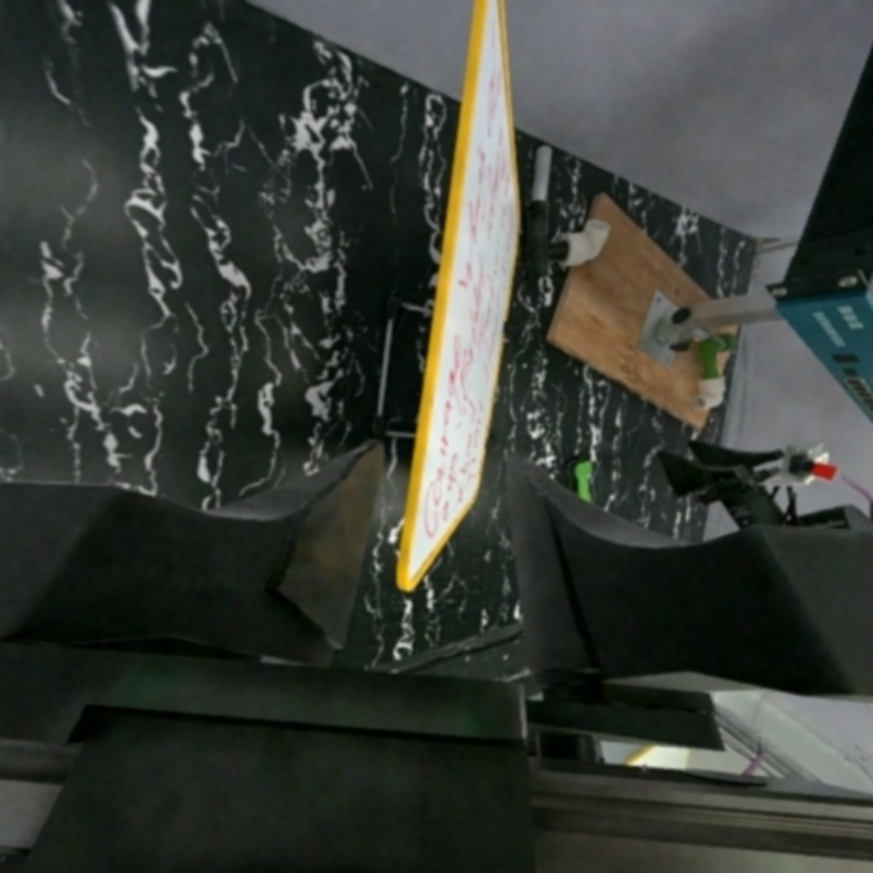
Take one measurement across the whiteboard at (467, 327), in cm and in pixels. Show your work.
Real size ≈ 35.8 cm
Edge pixels: (437, 552), (506, 50)
Size in the image = √((506 - 437)² + (552 - 50)²) = 507 px
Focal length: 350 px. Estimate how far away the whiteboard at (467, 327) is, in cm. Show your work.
Distance = focal length × real size / size in the image = 350 × 35.8 / 507 = 24.7 cm
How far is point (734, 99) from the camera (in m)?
0.388
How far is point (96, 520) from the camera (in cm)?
3.1
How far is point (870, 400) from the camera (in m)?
0.322
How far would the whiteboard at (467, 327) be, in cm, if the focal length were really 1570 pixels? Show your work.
Distance = focal length × real size / size in the image = 1570 × 35.8 / 507 = 110.9 cm
